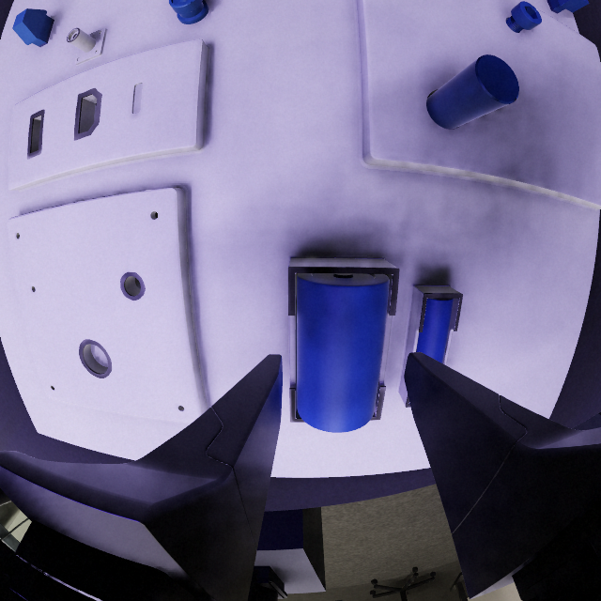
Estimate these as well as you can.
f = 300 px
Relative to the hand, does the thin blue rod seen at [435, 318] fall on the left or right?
Right.
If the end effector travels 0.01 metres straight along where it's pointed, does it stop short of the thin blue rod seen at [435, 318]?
Yes.
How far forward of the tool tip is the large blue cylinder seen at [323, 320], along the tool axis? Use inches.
Approximately 0.3 inches.
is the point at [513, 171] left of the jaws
No.
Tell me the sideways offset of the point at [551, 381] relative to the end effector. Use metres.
Right: 0.147 metres.
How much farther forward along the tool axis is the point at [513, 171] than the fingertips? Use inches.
Approximately 1.1 inches.
